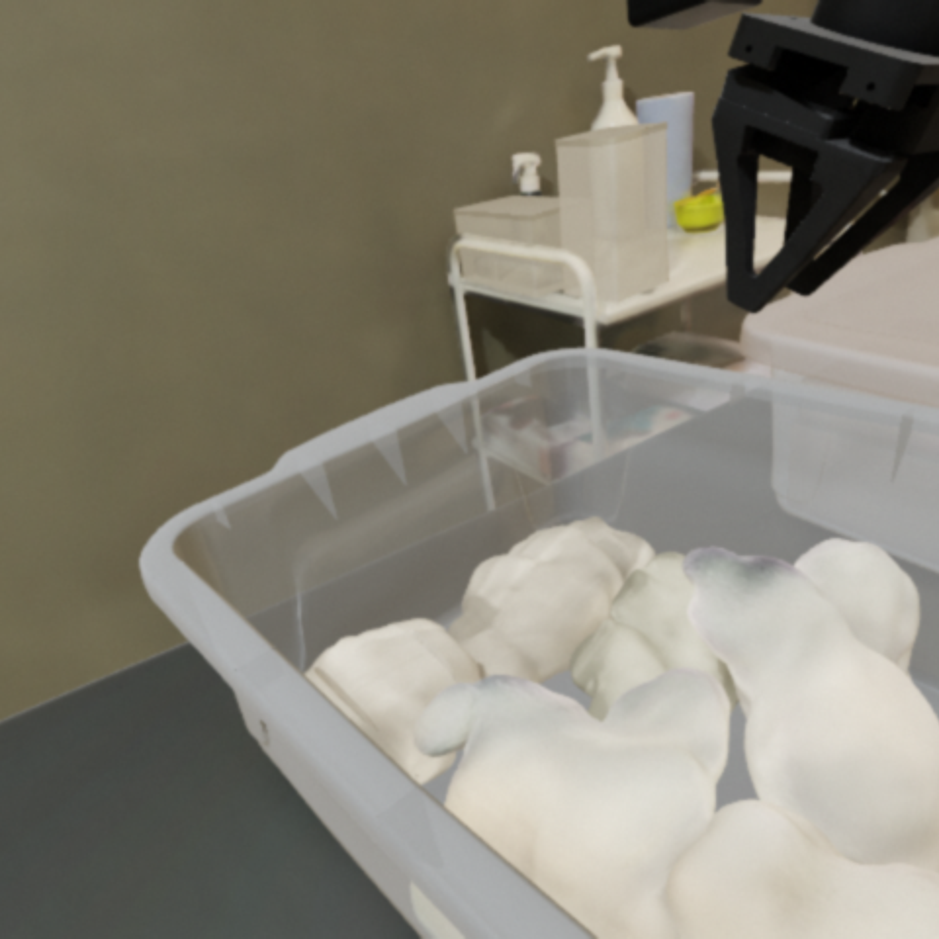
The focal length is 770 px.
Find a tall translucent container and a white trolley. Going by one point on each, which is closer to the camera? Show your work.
Tall translucent container: at (599, 202), depth ≈ 98.3 cm
White trolley: at (687, 265), depth ≈ 113.3 cm
Compare the depths: 98.3 < 113.3
Closer to the camera: tall translucent container
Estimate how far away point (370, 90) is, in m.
1.13
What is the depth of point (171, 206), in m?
1.04
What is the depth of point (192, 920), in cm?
29.2
